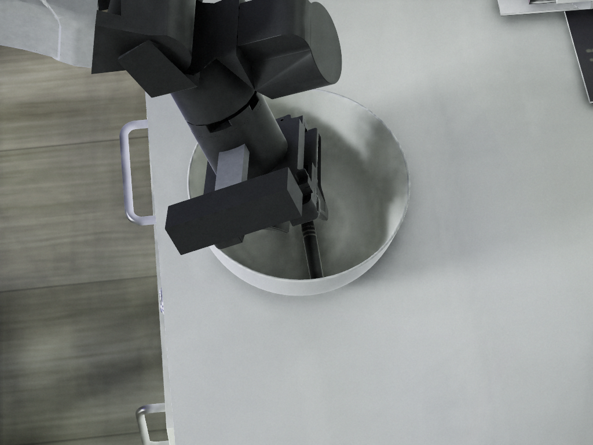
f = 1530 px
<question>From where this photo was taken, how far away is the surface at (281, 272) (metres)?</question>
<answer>1.20 m</answer>
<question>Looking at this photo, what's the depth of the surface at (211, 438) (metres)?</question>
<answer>1.14 m</answer>
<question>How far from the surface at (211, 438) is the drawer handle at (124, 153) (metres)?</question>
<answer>0.36 m</answer>
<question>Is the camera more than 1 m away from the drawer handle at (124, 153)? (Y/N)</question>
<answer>Y</answer>
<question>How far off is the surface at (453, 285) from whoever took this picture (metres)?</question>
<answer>1.21 m</answer>
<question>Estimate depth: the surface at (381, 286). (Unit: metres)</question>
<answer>1.20 m</answer>
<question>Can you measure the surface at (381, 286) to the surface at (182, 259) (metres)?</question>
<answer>0.16 m</answer>
